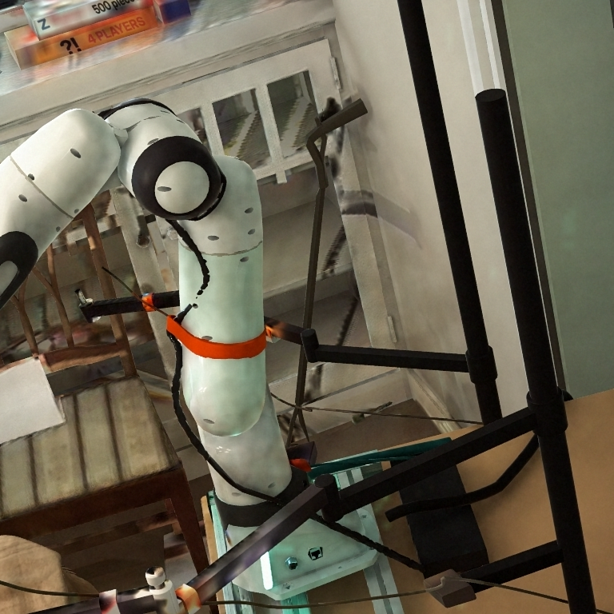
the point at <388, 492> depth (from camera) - 2.06m
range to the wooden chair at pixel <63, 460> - 3.59m
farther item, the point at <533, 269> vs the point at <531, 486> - the point at <531, 486>
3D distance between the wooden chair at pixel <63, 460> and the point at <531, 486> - 1.25m
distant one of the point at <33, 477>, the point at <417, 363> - the point at <33, 477>
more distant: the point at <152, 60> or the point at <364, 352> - the point at <152, 60>
